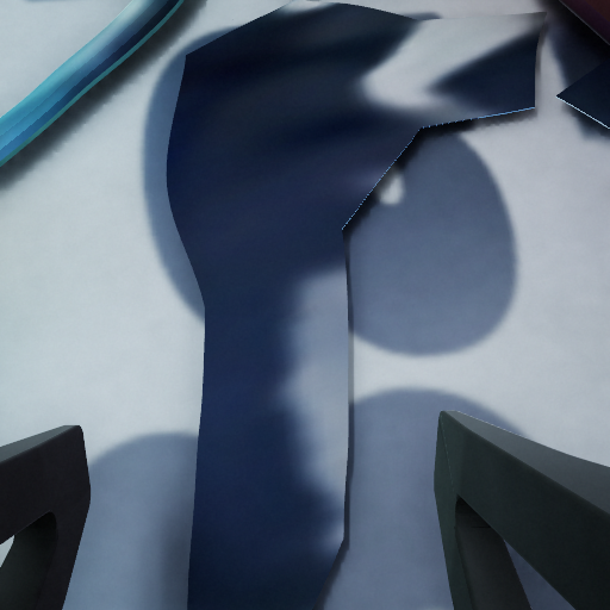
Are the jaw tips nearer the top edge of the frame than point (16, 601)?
Yes.
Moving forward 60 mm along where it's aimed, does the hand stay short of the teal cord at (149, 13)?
yes
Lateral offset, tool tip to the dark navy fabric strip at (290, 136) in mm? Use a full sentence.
The arm's lateral step to align the jaws with the dark navy fabric strip at (290, 136) is 4 mm right.
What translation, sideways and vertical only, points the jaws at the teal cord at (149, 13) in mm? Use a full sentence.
Before approaching the teal cord at (149, 13), the arm must first move 31 mm left and 68 mm up.
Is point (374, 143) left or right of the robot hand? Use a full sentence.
Horizontally, point (374, 143) is offset from the gripper to the right.
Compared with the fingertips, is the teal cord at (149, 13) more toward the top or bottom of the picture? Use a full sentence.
The teal cord at (149, 13) is closer to the top edge than the fingertips.
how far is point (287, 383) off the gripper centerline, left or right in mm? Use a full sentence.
I need to move sideways to line up with point (287, 383), and the move is 4 mm right.
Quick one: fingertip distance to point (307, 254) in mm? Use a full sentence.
Point (307, 254) is located 53 mm from the end effector's fingertips.
